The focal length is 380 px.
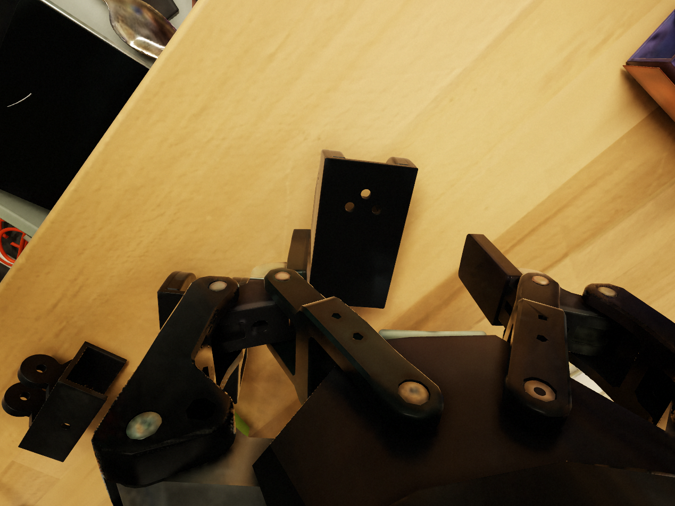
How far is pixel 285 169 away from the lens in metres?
0.221

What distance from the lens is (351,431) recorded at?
2.84 inches

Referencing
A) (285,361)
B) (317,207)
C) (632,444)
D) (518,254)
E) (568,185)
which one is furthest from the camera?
(518,254)

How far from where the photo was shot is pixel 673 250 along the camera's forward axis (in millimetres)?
261

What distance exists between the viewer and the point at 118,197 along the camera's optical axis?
224mm

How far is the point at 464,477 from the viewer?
65mm

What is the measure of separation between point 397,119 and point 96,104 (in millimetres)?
243

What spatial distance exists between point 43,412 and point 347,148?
25.7cm

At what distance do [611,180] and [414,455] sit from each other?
0.241 m

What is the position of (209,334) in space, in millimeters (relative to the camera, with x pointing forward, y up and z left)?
(94, -20, 31)

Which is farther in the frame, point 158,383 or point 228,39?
point 228,39

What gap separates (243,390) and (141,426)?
0.248 metres

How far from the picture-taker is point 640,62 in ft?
0.637

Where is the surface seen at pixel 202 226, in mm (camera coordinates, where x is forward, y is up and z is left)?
(235, 16, 83)

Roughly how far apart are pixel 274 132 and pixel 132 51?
202mm

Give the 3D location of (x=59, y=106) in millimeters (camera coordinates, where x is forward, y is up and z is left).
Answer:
(296, 114, 214)

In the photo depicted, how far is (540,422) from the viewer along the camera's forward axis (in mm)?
71

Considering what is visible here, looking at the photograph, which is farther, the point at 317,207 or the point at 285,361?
the point at 317,207

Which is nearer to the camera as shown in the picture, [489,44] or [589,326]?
[589,326]

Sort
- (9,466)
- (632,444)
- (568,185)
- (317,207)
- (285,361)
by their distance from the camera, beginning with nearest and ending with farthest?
(632,444)
(285,361)
(317,207)
(568,185)
(9,466)

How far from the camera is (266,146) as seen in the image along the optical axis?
0.214m

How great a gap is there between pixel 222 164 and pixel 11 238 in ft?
4.598

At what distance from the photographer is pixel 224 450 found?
0.236 feet
